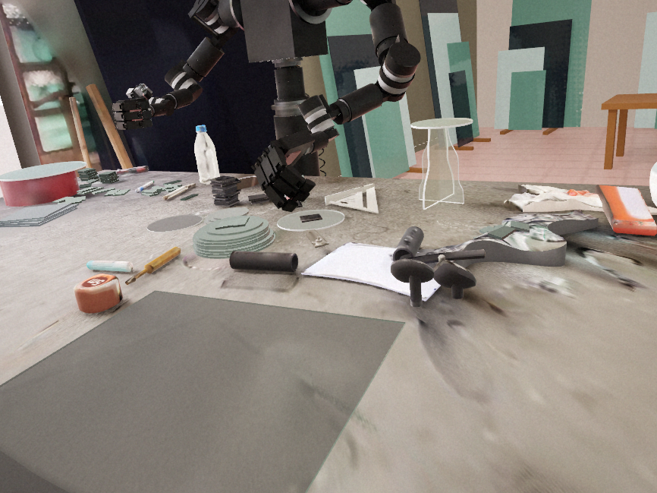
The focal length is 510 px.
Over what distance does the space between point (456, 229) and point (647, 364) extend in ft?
1.811

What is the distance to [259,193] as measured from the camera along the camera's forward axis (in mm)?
1622

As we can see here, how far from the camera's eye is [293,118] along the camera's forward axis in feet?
6.682

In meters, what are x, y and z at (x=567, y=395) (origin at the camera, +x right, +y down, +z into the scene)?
(0.267, 0.166, 0.579)

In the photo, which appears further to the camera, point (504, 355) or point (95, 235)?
point (95, 235)

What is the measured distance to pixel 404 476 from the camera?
1.615ft

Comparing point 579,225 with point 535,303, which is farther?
point 579,225

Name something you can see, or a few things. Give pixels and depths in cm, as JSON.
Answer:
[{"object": "white paper sheets", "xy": [351, 254], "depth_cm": 103.7}, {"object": "round glass disc", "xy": [167, 222], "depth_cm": 139.9}, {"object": "orange tape measure", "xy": [101, 287], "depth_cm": 89.2}, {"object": "transparent round-topped stand", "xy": [444, 161], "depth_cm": 129.2}]

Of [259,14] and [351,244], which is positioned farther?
[259,14]

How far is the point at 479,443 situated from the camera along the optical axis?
0.524 meters

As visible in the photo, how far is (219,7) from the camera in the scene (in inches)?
84.44

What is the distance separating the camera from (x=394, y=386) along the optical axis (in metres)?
0.624

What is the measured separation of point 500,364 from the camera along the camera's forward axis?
0.646m

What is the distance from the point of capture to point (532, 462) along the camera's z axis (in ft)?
1.621

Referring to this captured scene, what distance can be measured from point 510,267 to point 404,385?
395 mm

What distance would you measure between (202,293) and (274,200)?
1.260 feet

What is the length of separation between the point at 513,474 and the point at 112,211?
56.01 inches

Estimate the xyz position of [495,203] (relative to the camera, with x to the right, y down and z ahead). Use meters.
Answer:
(0.416, -0.109, 1.282)
